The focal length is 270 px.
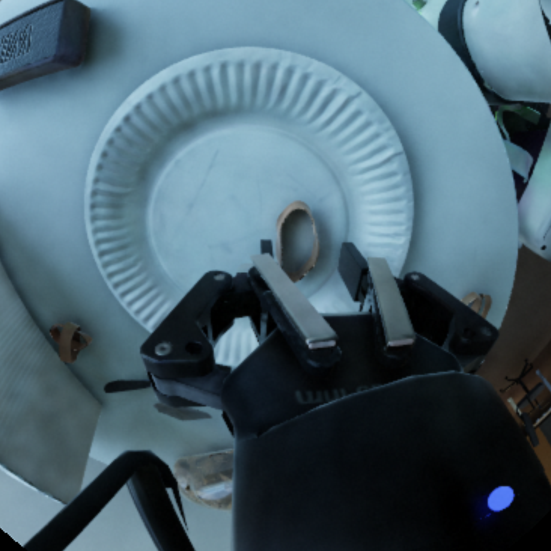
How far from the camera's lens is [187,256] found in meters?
0.18

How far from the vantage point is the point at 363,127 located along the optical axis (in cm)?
13.4

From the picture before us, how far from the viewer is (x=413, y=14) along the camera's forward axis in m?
0.10

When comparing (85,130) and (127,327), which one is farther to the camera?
(127,327)

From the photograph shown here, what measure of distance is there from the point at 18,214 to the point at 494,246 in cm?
44.0

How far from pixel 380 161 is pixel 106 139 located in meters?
0.17

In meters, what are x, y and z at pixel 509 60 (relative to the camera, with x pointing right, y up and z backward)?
(0.173, 0.143, -0.096)

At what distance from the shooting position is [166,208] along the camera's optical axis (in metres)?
0.17

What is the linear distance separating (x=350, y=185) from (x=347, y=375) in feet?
0.42

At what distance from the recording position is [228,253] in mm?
184

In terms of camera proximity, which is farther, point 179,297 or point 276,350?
point 179,297

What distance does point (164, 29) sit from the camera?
10.5cm

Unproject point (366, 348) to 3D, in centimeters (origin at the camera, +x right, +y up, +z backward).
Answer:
(3.1, -2.5, -8.7)

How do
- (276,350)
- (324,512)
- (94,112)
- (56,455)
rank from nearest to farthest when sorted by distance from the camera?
(324,512) → (276,350) → (94,112) → (56,455)

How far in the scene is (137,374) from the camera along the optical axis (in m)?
0.26

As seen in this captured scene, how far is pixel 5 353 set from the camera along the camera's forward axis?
0.540 ft

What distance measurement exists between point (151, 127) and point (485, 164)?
24.7 centimetres
